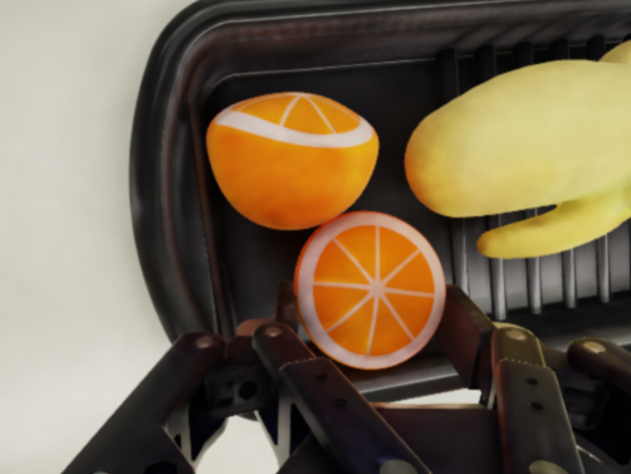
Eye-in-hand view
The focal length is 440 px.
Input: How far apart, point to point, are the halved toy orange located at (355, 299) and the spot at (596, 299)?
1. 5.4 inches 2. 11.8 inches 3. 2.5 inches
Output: 1
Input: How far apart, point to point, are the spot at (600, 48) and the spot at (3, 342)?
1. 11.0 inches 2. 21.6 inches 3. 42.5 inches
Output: 1
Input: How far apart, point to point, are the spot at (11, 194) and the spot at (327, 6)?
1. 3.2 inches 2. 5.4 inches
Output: 2
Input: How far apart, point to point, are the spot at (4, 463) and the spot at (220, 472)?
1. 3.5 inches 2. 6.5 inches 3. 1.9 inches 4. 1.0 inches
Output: 1
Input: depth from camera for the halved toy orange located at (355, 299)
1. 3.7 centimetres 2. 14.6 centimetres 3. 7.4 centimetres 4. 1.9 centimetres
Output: 2
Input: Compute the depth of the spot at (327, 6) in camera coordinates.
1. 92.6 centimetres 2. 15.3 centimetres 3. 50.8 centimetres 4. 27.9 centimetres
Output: 2
